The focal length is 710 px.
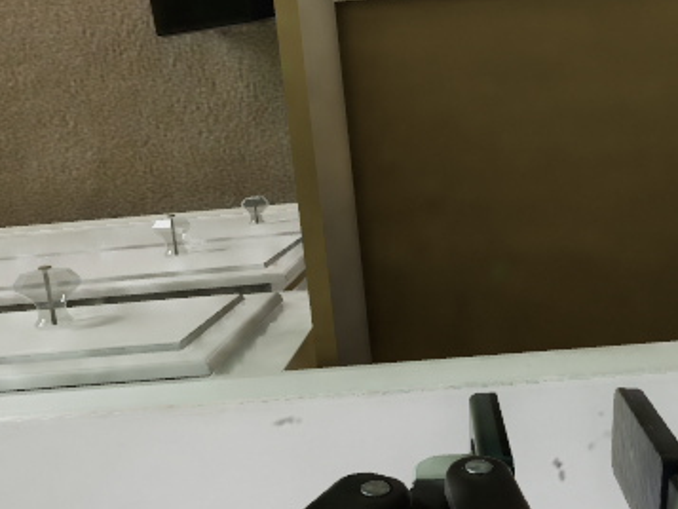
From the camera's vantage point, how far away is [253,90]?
1070 mm

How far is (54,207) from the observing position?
45.02 inches

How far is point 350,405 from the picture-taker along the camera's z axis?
0.215m

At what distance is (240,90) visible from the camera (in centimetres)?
107.3

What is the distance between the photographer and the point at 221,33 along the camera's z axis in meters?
1.064

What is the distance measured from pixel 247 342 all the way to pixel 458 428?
182 millimetres

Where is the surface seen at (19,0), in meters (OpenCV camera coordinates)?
(-0.454, -0.366, 1.099)

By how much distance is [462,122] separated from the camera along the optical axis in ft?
1.384

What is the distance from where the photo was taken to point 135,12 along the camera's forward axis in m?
1.077

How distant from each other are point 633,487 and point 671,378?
6.8 cm

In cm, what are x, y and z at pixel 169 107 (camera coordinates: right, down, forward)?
(-24.4, -21.7, 109.2)

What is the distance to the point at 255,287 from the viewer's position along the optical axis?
506mm

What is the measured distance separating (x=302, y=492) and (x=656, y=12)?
1.111ft

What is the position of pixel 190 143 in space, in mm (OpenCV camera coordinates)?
(-215, -165, 1097)

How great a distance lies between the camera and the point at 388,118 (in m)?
0.428

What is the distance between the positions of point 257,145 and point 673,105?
0.754 m

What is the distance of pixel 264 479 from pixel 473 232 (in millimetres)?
248
